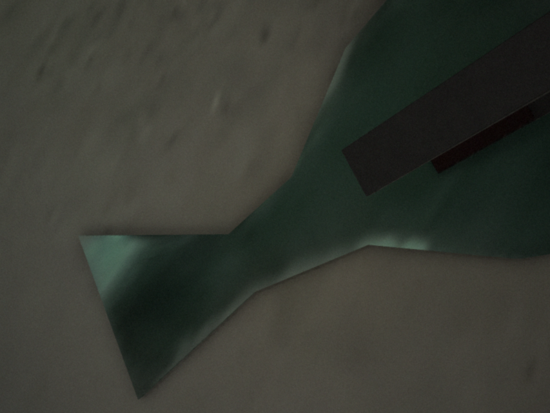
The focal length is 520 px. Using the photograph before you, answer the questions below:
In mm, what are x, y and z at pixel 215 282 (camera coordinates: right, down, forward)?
(-36, 46, 317)

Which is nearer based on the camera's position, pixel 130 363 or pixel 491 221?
pixel 491 221

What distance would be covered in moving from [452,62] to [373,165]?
12.7 centimetres

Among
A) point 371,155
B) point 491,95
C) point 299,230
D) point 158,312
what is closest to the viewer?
point 491,95

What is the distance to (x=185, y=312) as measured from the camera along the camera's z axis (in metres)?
0.321

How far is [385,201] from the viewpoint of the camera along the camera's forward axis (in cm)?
29.4

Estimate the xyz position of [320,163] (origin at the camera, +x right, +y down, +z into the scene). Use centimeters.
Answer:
(2.6, -2.5, 30.4)

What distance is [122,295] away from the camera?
1.090 feet

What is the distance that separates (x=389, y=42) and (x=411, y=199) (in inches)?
3.54

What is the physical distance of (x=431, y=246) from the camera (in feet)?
0.941

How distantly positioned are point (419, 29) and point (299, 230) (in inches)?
5.21

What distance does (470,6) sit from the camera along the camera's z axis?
0.285 metres

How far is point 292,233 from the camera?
0.306 metres

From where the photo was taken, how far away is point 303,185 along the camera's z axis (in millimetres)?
306

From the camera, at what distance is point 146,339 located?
0.327 meters

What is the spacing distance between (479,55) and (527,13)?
1.27 inches

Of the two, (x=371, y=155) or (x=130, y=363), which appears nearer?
(x=371, y=155)

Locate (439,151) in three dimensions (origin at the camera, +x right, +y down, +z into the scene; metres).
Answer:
(0.057, -0.019, 0.181)

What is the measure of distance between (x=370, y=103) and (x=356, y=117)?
11 mm

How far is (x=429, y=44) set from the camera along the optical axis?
0.290 metres

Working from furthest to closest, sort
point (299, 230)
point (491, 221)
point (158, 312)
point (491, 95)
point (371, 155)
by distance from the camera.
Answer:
point (158, 312)
point (299, 230)
point (491, 221)
point (371, 155)
point (491, 95)
